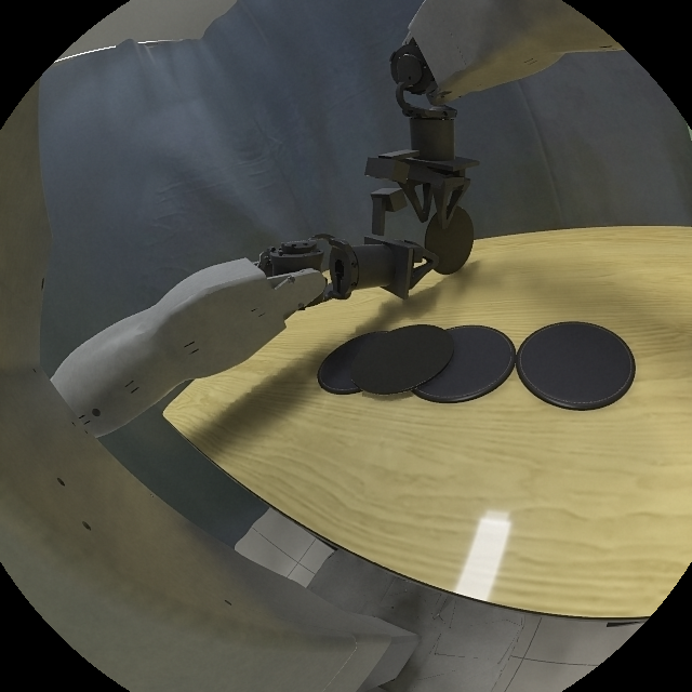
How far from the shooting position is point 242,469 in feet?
0.807

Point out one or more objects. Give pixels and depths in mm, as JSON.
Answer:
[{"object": "black coaster", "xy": [564, 363], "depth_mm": 182}]

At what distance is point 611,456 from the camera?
10.9cm

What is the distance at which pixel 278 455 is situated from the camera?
0.246 metres

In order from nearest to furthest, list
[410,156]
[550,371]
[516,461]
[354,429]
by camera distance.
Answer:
[516,461] < [550,371] < [354,429] < [410,156]

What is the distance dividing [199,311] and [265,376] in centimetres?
18.3

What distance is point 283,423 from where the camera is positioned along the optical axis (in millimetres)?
286

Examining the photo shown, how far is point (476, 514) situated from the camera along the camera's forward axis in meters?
0.132

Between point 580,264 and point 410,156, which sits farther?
point 580,264

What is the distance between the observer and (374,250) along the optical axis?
331 millimetres

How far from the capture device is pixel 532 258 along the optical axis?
362mm

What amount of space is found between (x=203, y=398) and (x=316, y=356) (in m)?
0.215

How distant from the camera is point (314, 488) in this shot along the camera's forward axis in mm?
199

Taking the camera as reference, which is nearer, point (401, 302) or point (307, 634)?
point (307, 634)

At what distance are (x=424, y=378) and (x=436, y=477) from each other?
95 millimetres

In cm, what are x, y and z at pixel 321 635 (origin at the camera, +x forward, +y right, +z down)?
(10.6, -1.5, 17.7)

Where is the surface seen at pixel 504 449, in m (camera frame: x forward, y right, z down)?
(0.159, 0.106, 0.069)

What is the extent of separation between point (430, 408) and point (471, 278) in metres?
0.259
